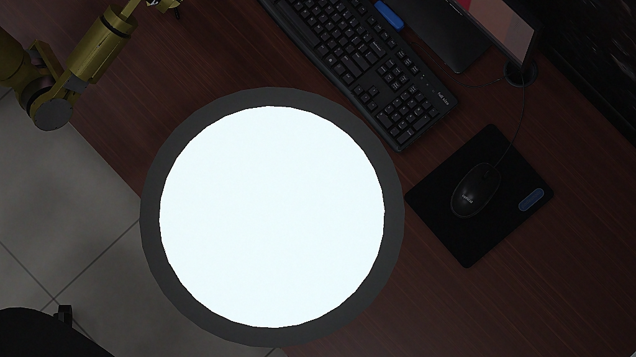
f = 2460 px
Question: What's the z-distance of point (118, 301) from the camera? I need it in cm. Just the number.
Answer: 520

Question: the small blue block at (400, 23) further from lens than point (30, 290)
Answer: no

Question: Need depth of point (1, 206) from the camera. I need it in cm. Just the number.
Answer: 525

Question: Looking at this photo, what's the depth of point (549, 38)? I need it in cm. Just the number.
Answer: 464

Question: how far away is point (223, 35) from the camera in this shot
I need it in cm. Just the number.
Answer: 453

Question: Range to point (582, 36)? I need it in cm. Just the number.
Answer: 443

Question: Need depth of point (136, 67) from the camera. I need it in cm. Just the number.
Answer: 453

